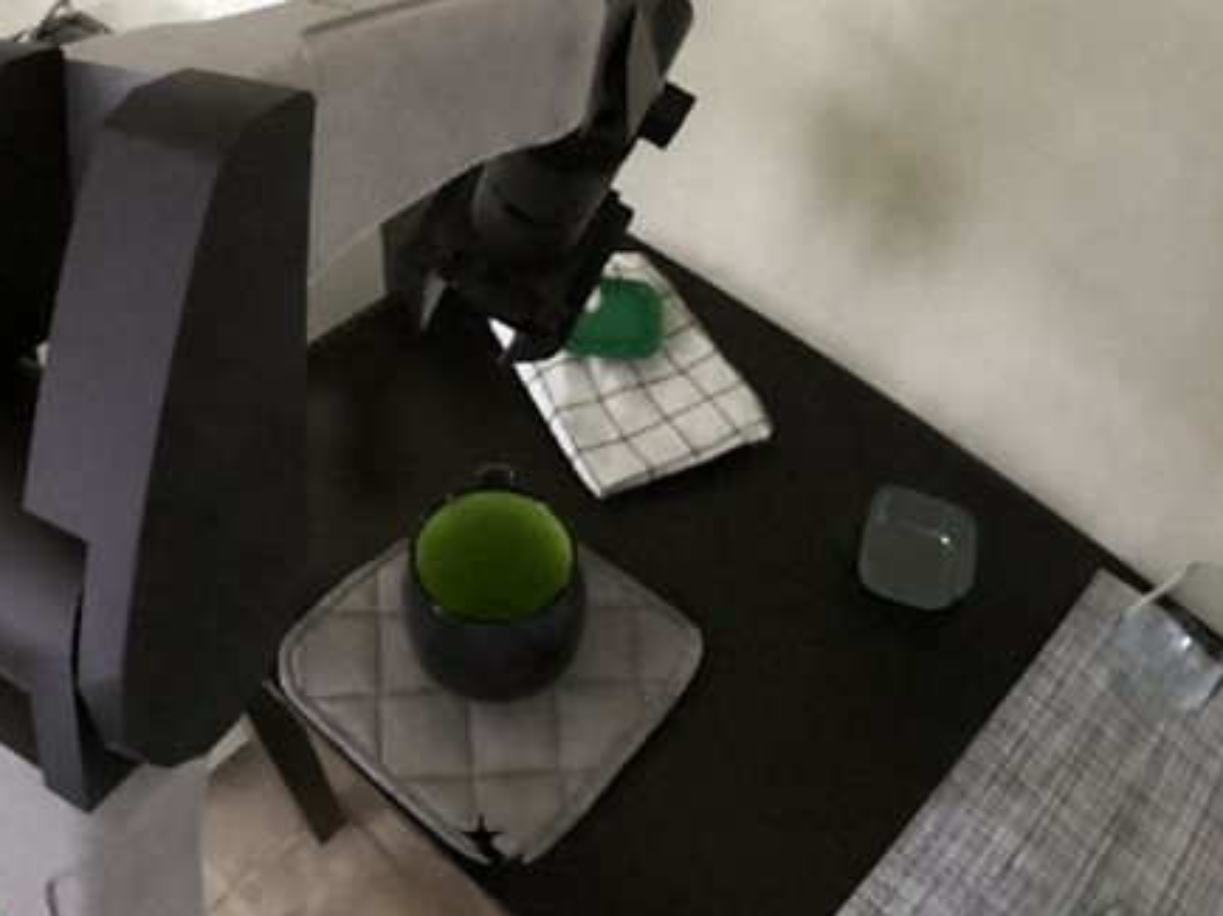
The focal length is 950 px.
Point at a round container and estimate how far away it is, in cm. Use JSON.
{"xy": [491, 646], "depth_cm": 46.7}
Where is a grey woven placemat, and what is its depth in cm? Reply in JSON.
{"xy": [1210, 872], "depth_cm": 54.0}
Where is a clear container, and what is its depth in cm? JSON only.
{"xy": [939, 562], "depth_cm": 66.6}
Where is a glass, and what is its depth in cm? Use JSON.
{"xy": [1170, 629], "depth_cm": 54.4}
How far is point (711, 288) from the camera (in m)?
0.81
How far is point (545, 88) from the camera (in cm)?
27.1
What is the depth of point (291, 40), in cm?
16.2
